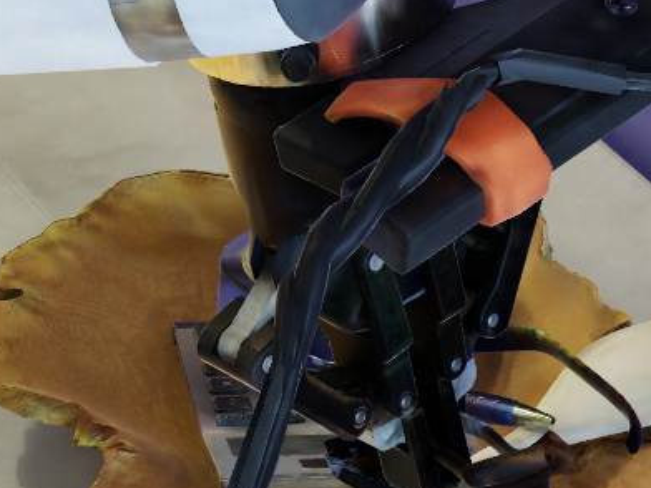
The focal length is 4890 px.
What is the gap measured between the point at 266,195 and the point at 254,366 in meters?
0.052

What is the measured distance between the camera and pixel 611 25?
141.9cm

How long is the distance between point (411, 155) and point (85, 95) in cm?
69.7

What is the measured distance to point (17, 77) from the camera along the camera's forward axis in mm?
2069

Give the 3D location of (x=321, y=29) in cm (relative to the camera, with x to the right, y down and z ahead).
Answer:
(-0.1, -5.8, 131.6)

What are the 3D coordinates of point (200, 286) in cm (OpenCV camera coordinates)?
(-4.8, 1.6, 186.7)

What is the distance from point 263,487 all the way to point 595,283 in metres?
0.598

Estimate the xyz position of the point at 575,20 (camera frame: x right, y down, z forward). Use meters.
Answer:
(0.073, -0.065, 1.419)

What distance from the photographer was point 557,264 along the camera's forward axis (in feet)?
6.025

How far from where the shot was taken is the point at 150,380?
5.971 feet

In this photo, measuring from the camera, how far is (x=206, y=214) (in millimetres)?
1884

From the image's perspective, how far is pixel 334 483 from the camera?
172.4 cm

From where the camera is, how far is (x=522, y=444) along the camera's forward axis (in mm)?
1709

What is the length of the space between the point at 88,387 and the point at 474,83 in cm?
45.0

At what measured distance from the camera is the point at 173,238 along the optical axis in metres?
1.876

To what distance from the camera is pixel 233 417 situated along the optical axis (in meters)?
1.773
